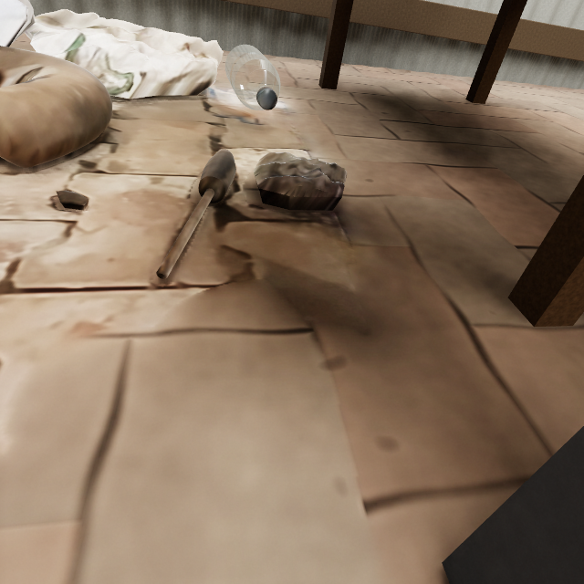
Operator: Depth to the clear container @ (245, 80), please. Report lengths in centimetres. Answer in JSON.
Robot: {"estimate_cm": 62.2}
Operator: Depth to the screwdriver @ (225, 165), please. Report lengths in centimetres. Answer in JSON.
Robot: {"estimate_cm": 40.8}
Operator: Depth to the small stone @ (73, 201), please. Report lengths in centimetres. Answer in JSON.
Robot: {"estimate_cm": 35.1}
